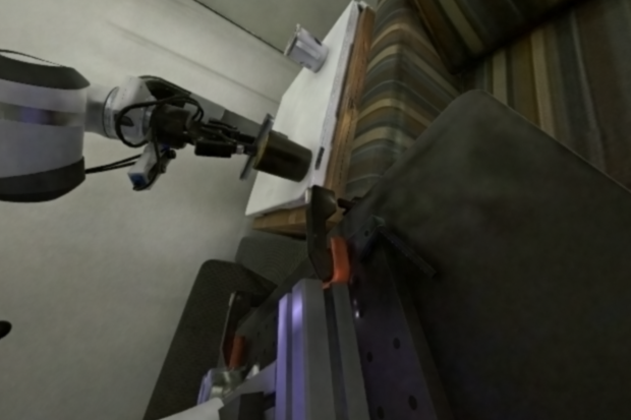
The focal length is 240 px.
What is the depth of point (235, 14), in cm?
122.2
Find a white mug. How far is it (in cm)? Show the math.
Location: (304, 48)
Opposite edges: (299, 64), (316, 38)
Size in pixels = sqrt((316 - 299)**2 + (64 - 38)**2) = 31 px
Real size ~ 8.6 cm
Depth = focal length * real size / size in pixels = 240 * 8.6 / 31 = 66.6 cm
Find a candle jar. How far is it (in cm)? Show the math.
Location: (273, 155)
Opposite edges: (277, 175), (293, 141)
Size in pixels = sqrt((293 - 277)**2 + (175 - 141)**2) = 38 px
Real size ~ 8.2 cm
Depth = focal length * real size / size in pixels = 240 * 8.2 / 38 = 51.8 cm
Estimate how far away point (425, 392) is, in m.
0.112
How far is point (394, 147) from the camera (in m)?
0.430
